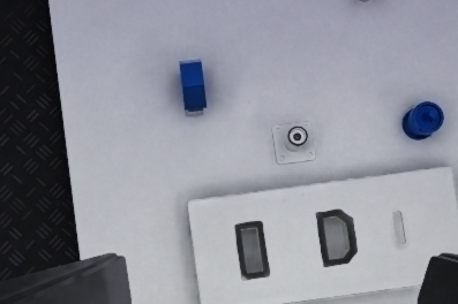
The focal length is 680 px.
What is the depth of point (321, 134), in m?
0.307
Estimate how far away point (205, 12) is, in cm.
31.0
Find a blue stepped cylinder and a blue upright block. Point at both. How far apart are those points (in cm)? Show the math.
Blue stepped cylinder: pixel (420, 123), depth ≈ 29.4 cm
Blue upright block: pixel (188, 78), depth ≈ 28.1 cm
Difference in the image plane ≈ 10.0 cm
Depth difference = 29.4 - 28.1 = 1.3 cm
Total distance = sqrt(difference in the image plane^2 + depth difference^2) = sqrt(10.0^2 + 1.3^2) = 10.1 cm
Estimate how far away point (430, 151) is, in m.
0.306
